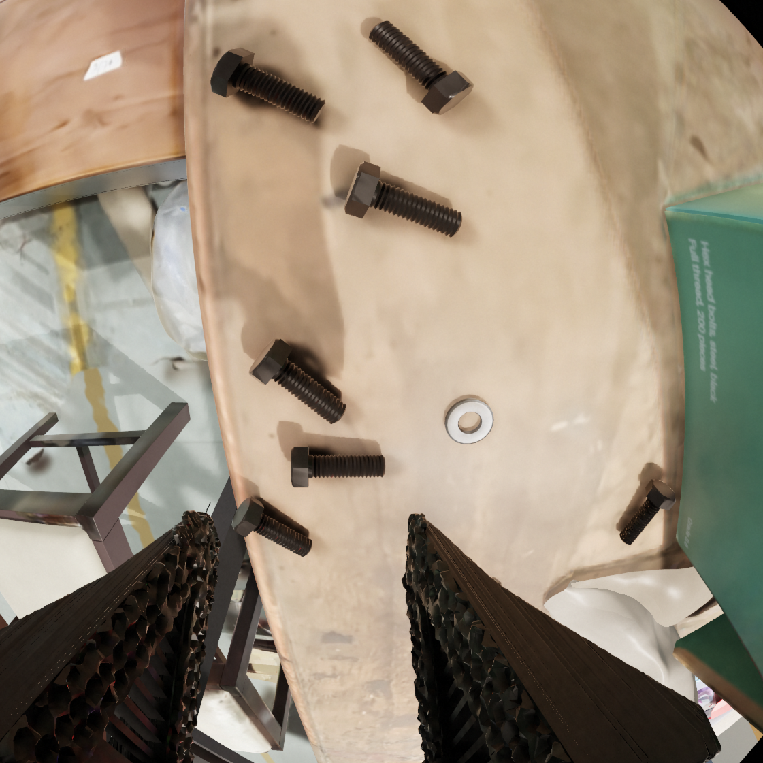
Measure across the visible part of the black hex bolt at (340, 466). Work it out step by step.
Real size ≈ 3.0 cm
Edges: (290, 466), (385, 466)
Apparent size = 385 − 290 = 95 px
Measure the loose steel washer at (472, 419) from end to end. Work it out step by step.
Real size ≈ 1.6 cm
Edges: (447, 432), (491, 410)
Apparent size = √((491 − 447)² + (432 − 410)²) = 49 px
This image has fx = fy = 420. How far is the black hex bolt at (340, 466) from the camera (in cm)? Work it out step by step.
Distance from the camera = focal length × real size / apparent size = 420 × 3.0 / 95 = 13.3 cm
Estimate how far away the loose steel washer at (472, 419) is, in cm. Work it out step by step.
Distance from the camera = focal length × real size / apparent size = 420 × 1.6 / 49 = 13.7 cm
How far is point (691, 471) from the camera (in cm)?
13.5
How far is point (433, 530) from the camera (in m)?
0.087
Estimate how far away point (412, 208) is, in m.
0.099
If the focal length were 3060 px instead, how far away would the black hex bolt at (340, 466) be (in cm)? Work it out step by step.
Distance from the camera = focal length × real size / apparent size = 3060 × 3.0 / 95 = 96.6 cm
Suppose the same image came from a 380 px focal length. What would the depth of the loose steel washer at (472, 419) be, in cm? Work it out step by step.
Distance from the camera = focal length × real size / apparent size = 380 × 1.6 / 49 = 12.4 cm
